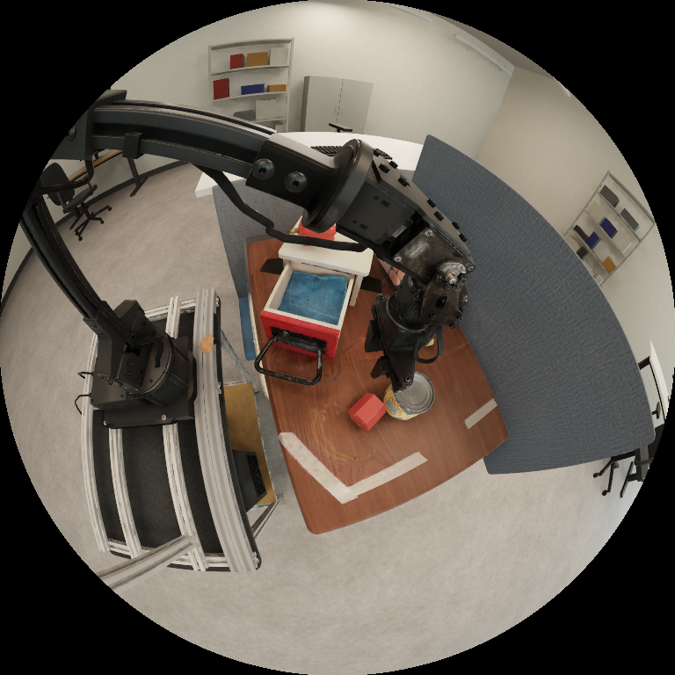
the red hexagonal block at <365, 417>–the drawer at <284, 333> distance	16.4 cm
depth order pixel <313, 193> vs the drawer at <284, 333> - farther	the drawer at <284, 333>
sensor-to-red hexagonal block at <365, 417> distance	30.4 cm
extra depth of pixel <295, 588> over pixel <344, 500>	28.6 cm
pixel <399, 545> z distance from camera	70.8 cm
